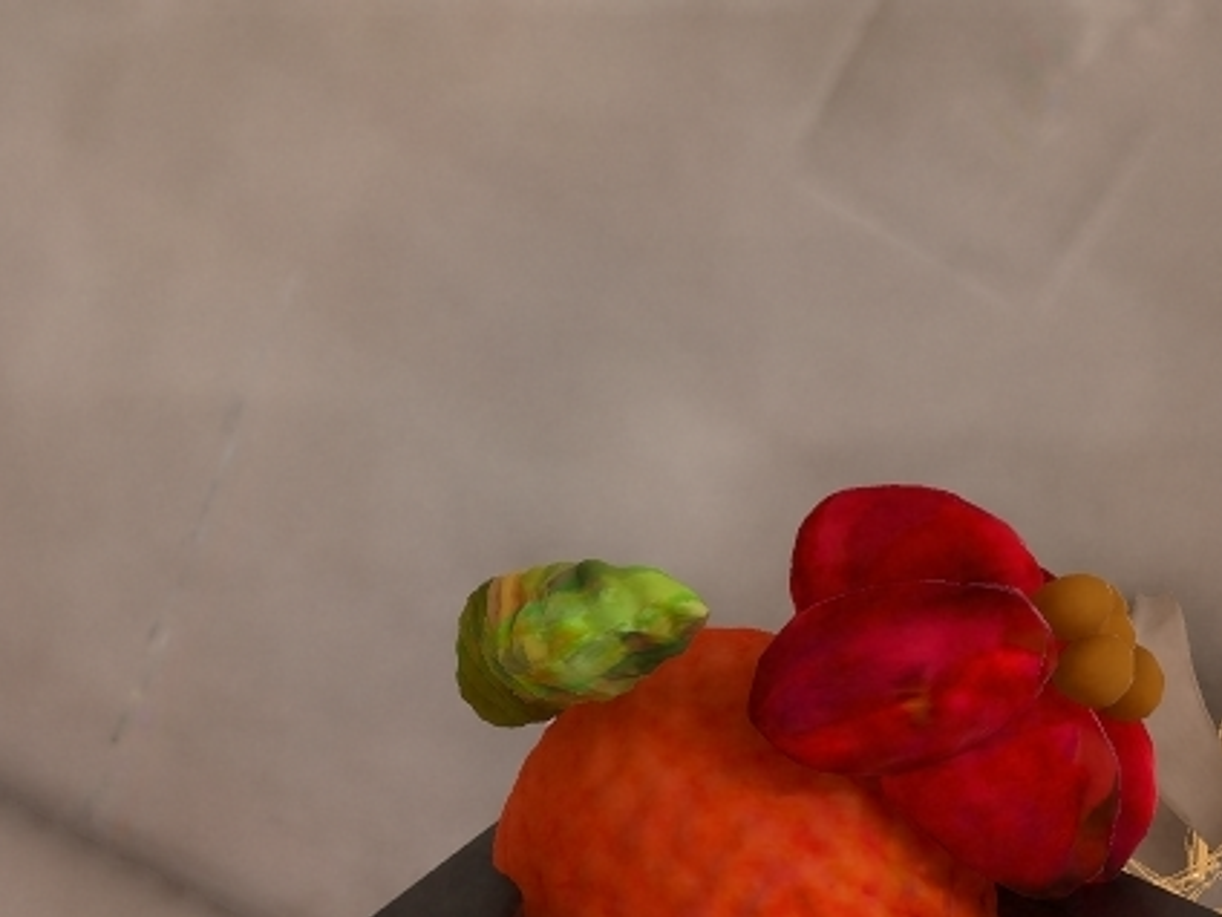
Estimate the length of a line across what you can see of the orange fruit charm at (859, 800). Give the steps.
Real size ≈ 4.6 cm
Edge pixels: (510, 878), (1149, 737)
Size in pixels = √((1149 - 510)² + (878 - 737)²) = 654 px
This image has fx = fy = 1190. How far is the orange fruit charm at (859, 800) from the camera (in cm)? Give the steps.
Depth = focal length · real size / size in pixels = 1190 · 4.6 / 654 = 8.4 cm
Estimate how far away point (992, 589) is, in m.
0.08
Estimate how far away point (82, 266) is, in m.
0.15
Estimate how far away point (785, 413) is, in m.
0.15
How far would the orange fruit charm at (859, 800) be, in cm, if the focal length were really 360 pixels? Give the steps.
Depth = focal length · real size / size in pixels = 360 · 4.6 / 654 = 2.5 cm
